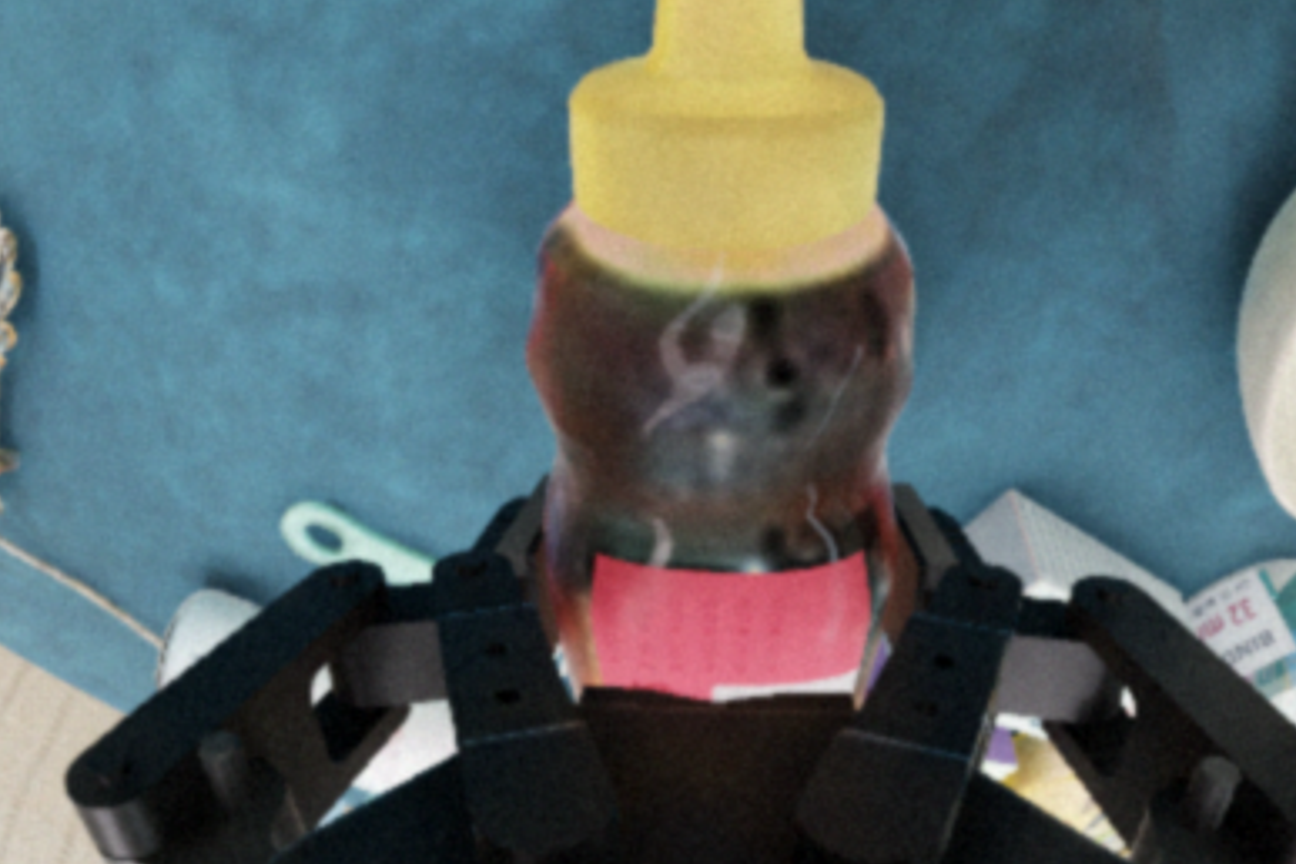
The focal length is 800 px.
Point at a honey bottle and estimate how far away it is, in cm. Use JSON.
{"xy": [761, 514], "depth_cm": 10.6}
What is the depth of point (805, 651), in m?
0.121
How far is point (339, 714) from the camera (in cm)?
10.0
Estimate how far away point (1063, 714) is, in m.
0.106
